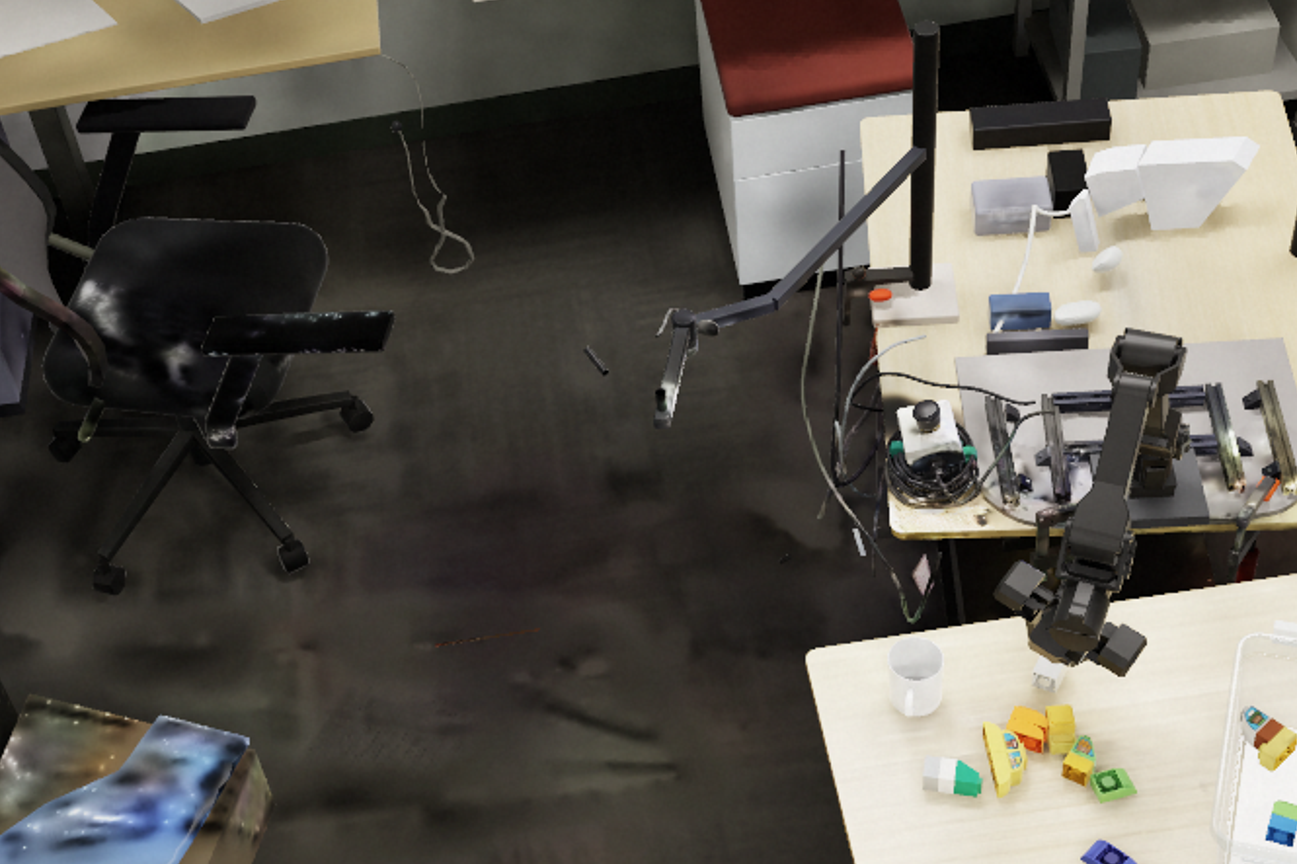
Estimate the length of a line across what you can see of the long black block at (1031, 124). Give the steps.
Physical size ≈ 22.4 cm
Edge pixels: (969, 129), (1111, 118)
Size in pixels = √((1111 − 969)² + (129 − 118)²) = 142 px
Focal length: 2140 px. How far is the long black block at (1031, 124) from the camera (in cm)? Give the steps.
Depth = focal length × physical size / size in pixels = 2140 × 22.4 / 142 = 337.6 cm
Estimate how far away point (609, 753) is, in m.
3.848
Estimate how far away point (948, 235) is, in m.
3.412
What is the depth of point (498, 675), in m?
4.006
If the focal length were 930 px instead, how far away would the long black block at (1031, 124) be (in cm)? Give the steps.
Depth = focal length × physical size / size in pixels = 930 × 22.4 / 142 = 146.7 cm
